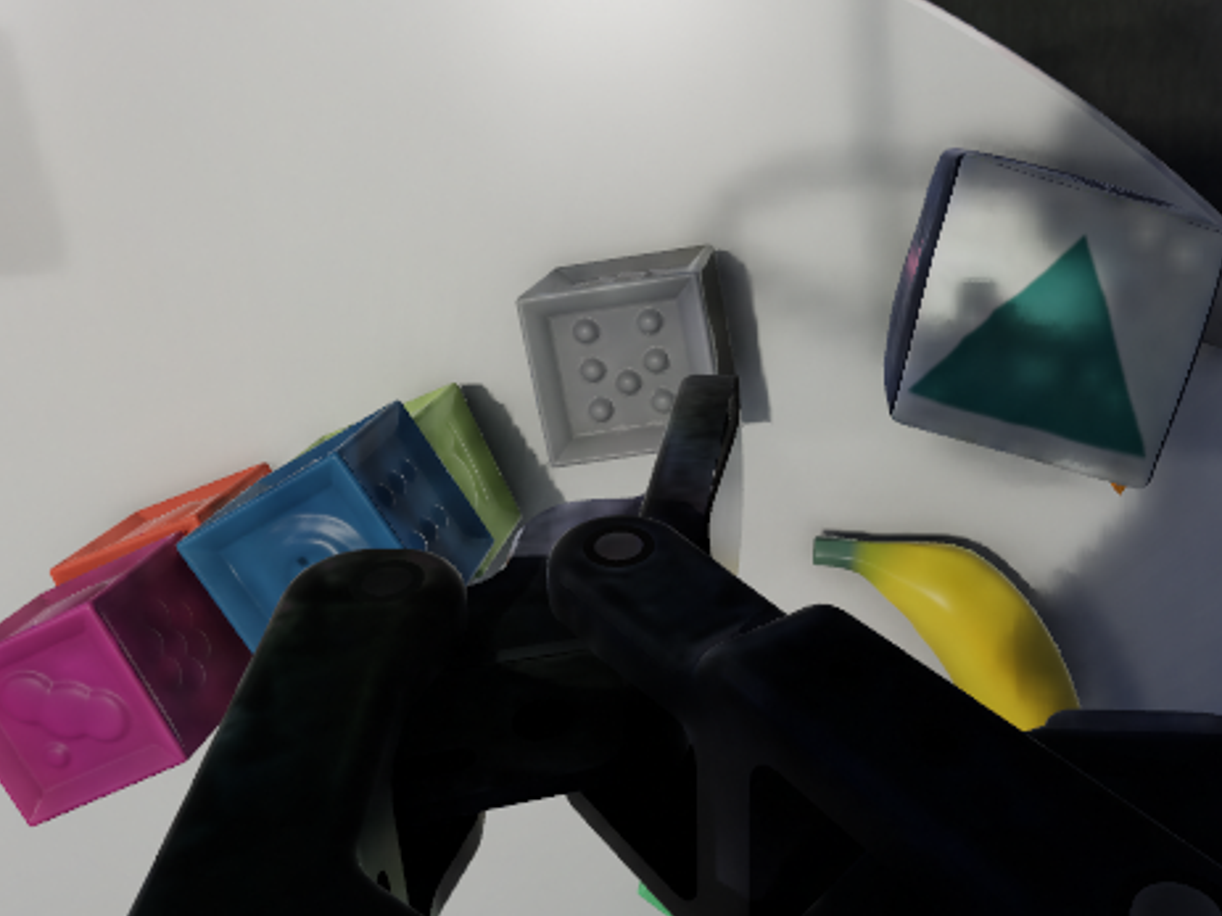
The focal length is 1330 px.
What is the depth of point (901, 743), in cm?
8.4
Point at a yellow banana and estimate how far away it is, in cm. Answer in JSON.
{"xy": [964, 611], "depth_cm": 43.5}
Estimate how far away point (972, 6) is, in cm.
113.7
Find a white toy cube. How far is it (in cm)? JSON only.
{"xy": [991, 360], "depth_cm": 36.7}
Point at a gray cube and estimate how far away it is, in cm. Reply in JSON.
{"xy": [587, 399], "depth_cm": 40.5}
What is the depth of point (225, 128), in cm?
43.9
